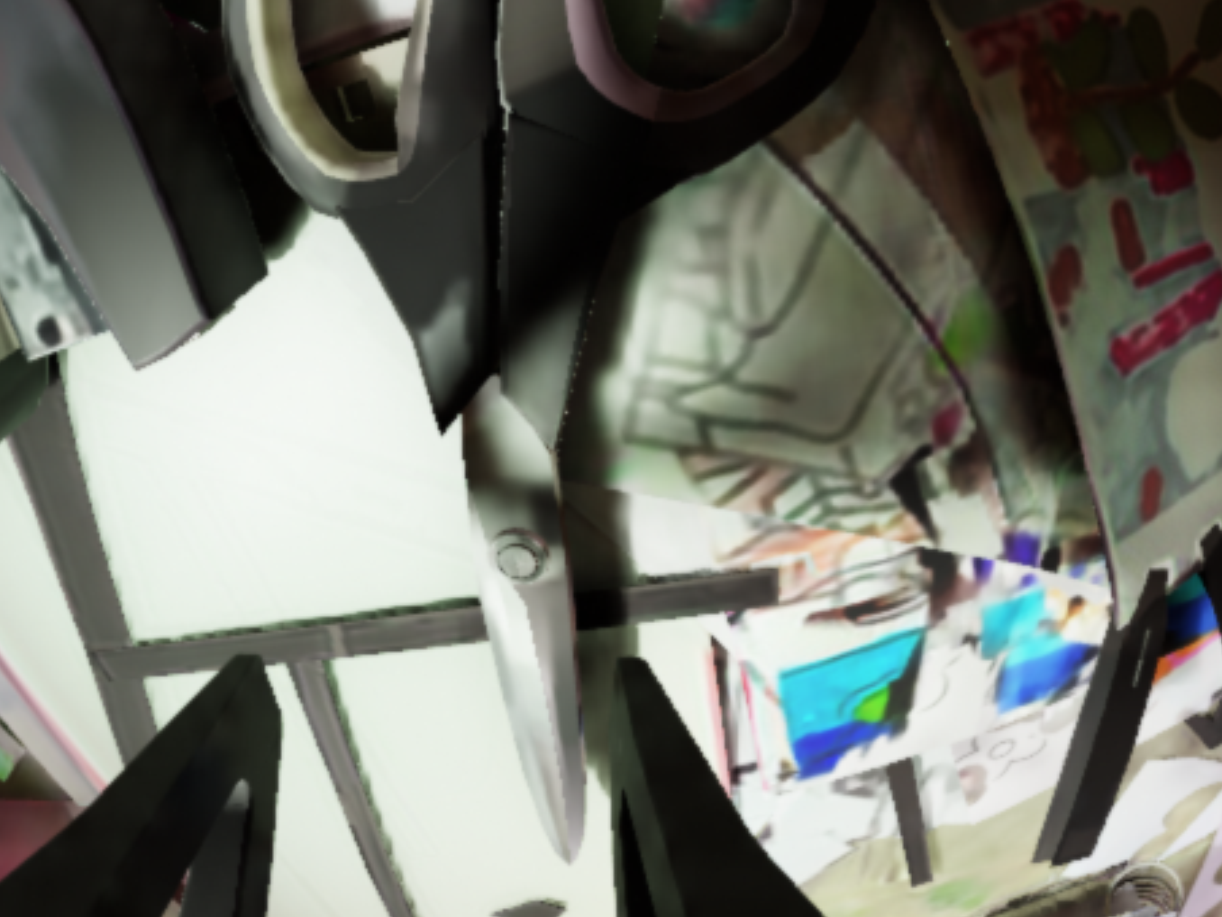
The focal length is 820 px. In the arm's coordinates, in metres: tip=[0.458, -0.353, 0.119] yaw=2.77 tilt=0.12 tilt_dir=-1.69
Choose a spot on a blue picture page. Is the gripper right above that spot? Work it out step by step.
Blue picture page: pixel (844, 693)
Going straight down, the gripper lands at: (471, 491)
Offset right in the image ~ 0.074 m
Offset up in the image ~ -0.045 m
Image right, in the arm's axes = (cos(yaw), sin(yaw)) = (cos(2.77), sin(2.77)) = (-0.932, 0.363)
Image up, in the arm's axes = (-sin(yaw), cos(yaw)) = (-0.363, -0.932)
Move = offset right * image right + offset up * image up = 0.074 * (-0.932, 0.363) + (-0.045) * (-0.363, -0.932) = (-0.053, 0.069) m
Goal = tip + move = (0.458, -0.353) + (-0.053, 0.069) = (0.405, -0.284) m
Length of the move = sqrt((-0.053)**2 + 0.069**2) = 0.087 m
Lined up (within 0.02 m)? 0.087 >= 0.02, so no
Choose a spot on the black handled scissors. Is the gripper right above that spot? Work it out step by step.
Black handled scissors: pixel (439, 261)
Going straight down, the gripper lands at: (471, 491)
Offset right in the image ~ -0.002 m
Offset up in the image ~ 0.043 m
Image right, in the arm's axes = (cos(yaw), sin(yaw)) = (cos(2.77), sin(2.77)) = (-0.932, 0.363)
Image up, in the arm's axes = (-sin(yaw), cos(yaw)) = (-0.363, -0.932)
Move = offset right * image right + offset up * image up = -0.002 * (-0.932, 0.363) + 0.043 * (-0.363, -0.932) = (-0.014, -0.041) m
Goal = tip + move = (0.458, -0.353) + (-0.014, -0.041) = (0.444, -0.394) m
Length of the move = sqrt((-0.014)**2 + (-0.041)**2) = 0.043 m
Lined up (within 0.02 m)? 0.043 >= 0.02, so no
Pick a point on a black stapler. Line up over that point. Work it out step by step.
Black stapler: pixel (47, 58)
Going straight down, the gripper lands at: (471, 491)
Offset right in the image ~ -0.044 m
Offset up in the image ~ 0.075 m
Image right, in the arm's axes = (cos(yaw), sin(yaw)) = (cos(2.77), sin(2.77)) = (-0.932, 0.363)
Image up, in the arm's axes = (-sin(yaw), cos(yaw)) = (-0.363, -0.932)
Move = offset right * image right + offset up * image up = -0.044 * (-0.932, 0.363) + 0.075 * (-0.363, -0.932) = (0.014, -0.086) m
Goal = tip + move = (0.458, -0.353) + (0.014, -0.086) = (0.472, -0.439) m
Length of the move = sqrt(0.014**2 + (-0.086)**2) = 0.087 m
Lined up before the move (within 0.02 m)? 0.087 >= 0.02, so no
